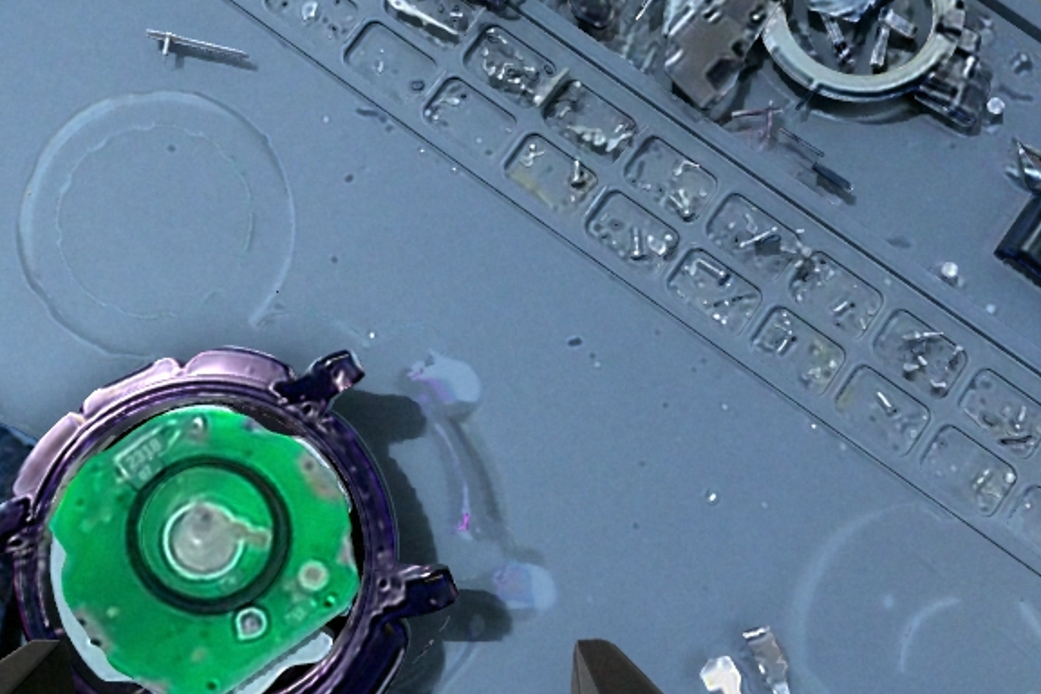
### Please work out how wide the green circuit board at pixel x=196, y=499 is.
3.6 cm

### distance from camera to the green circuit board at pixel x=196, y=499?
12.7 cm

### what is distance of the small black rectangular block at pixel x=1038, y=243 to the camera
14.6 cm

